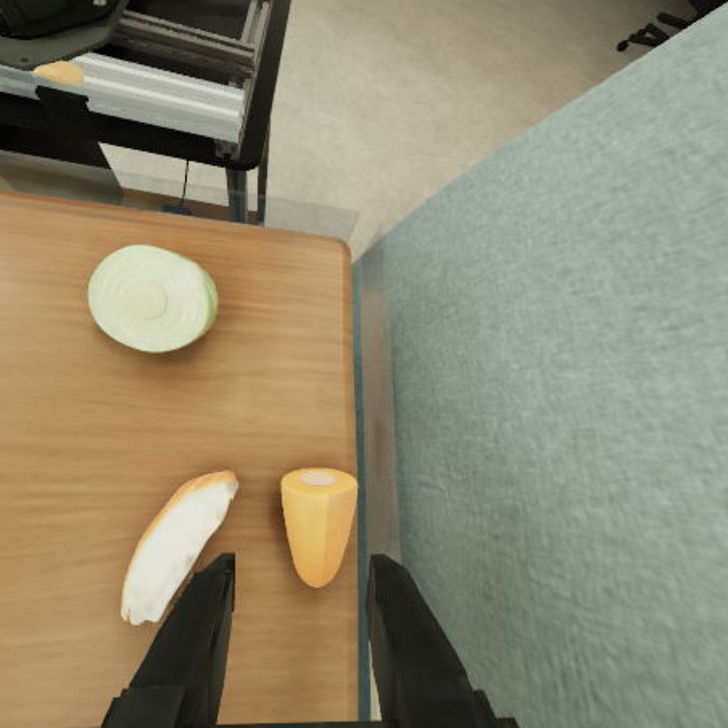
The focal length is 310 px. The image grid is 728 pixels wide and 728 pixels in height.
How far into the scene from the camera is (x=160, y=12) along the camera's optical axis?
233 mm

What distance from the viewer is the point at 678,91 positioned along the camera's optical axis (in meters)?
0.153

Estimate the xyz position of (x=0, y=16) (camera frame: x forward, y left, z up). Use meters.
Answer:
(0.139, 0.248, 0.237)

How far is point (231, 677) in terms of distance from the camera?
153mm

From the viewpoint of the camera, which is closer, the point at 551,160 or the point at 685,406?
the point at 685,406

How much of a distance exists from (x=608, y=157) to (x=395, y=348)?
179mm

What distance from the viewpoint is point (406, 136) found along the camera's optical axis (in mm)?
1186

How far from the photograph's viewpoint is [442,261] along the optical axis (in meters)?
0.243

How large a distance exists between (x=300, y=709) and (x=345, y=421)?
11.8cm

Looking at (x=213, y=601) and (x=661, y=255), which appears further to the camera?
(x=661, y=255)

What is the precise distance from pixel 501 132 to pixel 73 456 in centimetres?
186.0

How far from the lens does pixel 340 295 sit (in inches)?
8.07

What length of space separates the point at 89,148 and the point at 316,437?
712mm

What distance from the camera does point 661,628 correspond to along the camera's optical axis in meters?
0.157

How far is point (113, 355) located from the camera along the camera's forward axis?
6.01 inches

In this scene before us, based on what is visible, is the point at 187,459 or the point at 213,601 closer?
the point at 213,601

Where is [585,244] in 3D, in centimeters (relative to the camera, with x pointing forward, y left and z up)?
(17.7, -11.6, 7.0)
